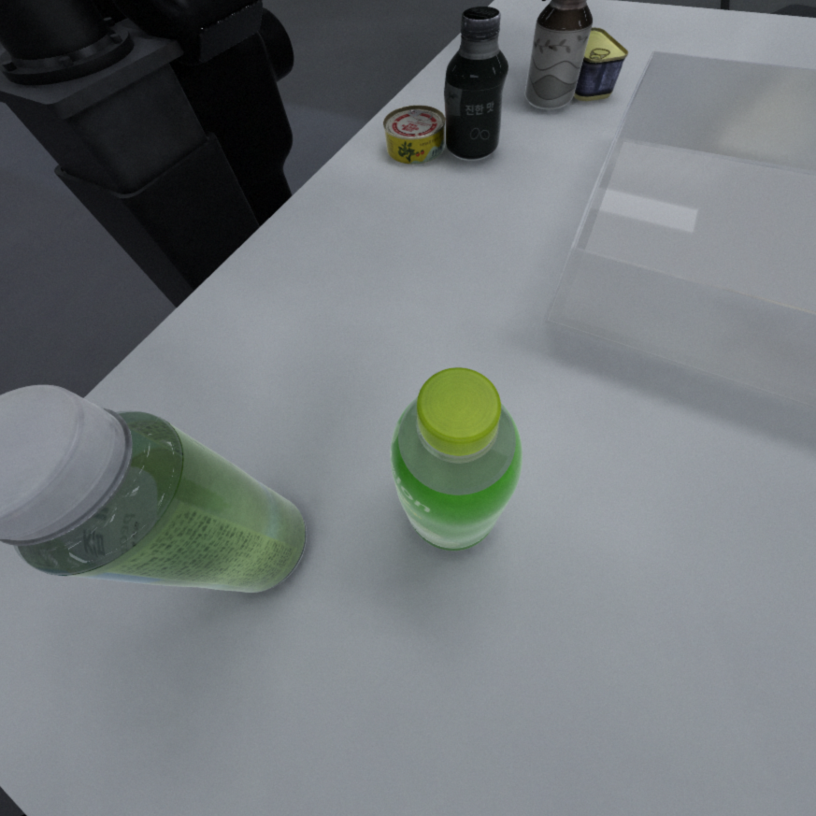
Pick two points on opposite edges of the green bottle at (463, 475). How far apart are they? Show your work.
Actual size ≈ 5.4 cm
Edge pixels: (391, 470), (518, 480)
Apparent size = √((518 - 391)² + (480 - 470)²) = 127 px
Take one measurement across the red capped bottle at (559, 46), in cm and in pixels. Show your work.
Actual size ≈ 6.6 cm
Edge pixels: (532, 40), (584, 53)
Apparent size = √((584 - 532)² + (53 - 40)²) = 54 px
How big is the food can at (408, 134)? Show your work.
Actual size ≈ 7.2 cm
Edge pixels: (385, 137), (444, 131)
Apparent size = √((444 - 385)² + (137 - 131)²) = 59 px
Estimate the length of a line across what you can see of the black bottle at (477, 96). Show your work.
Actual size ≈ 6.5 cm
Edge pixels: (444, 92), (502, 99)
Apparent size = √((502 - 444)² + (99 - 92)²) = 58 px
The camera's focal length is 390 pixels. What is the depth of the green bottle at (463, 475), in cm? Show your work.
Depth = focal length · actual size / apparent size = 390 · 5.4 / 127 = 16.6 cm
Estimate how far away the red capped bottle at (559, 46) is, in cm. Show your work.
Depth = focal length · actual size / apparent size = 390 · 6.6 / 54 = 47.7 cm
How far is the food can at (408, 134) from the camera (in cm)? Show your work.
Depth = focal length · actual size / apparent size = 390 · 7.2 / 59 = 47.6 cm
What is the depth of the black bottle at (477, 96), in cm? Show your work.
Depth = focal length · actual size / apparent size = 390 · 6.5 / 58 = 43.7 cm
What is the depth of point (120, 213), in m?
0.509
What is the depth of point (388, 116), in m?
0.482
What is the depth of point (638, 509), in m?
0.255
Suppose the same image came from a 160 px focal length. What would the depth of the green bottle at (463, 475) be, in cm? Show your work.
Depth = focal length · actual size / apparent size = 160 · 5.4 / 127 = 6.8 cm
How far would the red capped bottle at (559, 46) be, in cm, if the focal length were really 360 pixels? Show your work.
Depth = focal length · actual size / apparent size = 360 · 6.6 / 54 = 44.0 cm
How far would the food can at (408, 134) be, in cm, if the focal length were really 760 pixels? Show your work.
Depth = focal length · actual size / apparent size = 760 · 7.2 / 59 = 92.7 cm
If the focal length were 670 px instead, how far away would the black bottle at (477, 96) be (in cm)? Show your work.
Depth = focal length · actual size / apparent size = 670 · 6.5 / 58 = 75.1 cm
